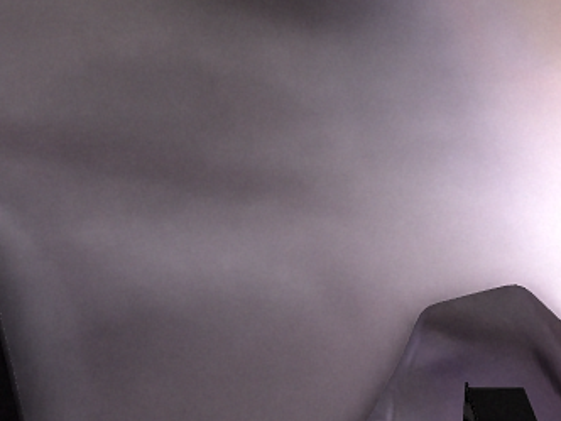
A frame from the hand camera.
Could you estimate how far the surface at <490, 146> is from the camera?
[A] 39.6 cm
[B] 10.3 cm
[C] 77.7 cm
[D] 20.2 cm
A
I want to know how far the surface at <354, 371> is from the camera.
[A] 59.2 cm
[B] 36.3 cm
B
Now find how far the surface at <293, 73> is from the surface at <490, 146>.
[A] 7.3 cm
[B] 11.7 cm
A
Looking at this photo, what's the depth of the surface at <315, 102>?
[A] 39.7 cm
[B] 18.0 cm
A
